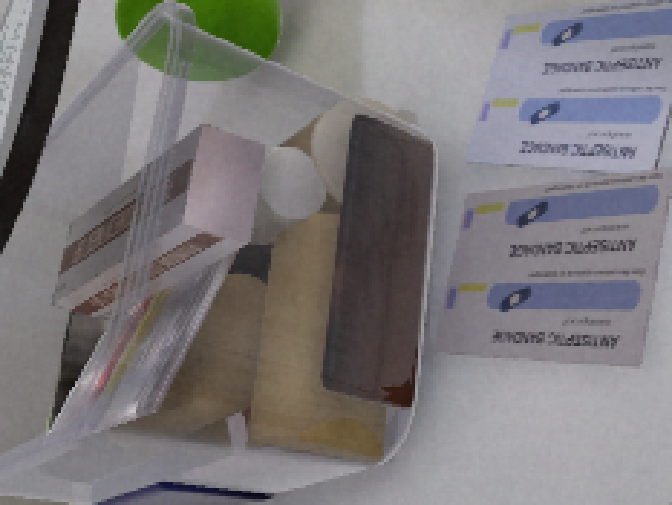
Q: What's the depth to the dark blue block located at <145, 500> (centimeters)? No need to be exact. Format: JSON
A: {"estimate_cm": 41}
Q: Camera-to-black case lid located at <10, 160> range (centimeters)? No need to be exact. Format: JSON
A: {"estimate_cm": 26}
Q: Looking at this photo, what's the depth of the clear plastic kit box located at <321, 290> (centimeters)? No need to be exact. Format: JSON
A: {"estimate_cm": 33}
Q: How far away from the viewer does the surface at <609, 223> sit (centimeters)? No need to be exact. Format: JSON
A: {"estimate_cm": 29}
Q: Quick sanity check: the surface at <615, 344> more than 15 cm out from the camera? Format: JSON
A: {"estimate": true}
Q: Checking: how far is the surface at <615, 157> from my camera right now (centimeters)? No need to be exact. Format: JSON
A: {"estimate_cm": 29}
